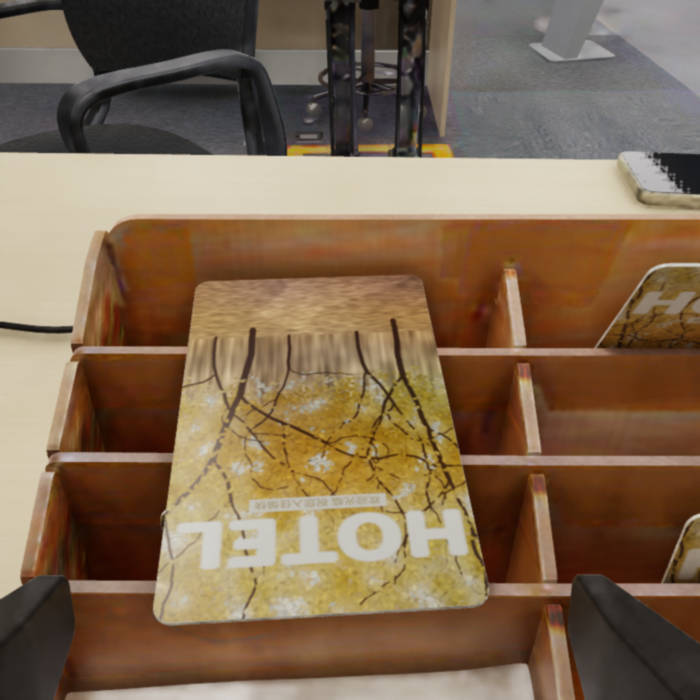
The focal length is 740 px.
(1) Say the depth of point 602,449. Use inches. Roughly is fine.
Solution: 7 in
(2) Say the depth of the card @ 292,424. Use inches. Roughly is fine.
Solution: 6 in
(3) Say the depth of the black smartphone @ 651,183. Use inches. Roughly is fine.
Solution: 19 in
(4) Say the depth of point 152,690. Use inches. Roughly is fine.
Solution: 6 in
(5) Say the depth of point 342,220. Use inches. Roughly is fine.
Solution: 7 in
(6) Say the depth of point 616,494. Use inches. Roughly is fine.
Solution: 6 in
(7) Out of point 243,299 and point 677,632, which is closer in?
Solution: point 677,632
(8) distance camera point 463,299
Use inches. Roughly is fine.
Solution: 7 in
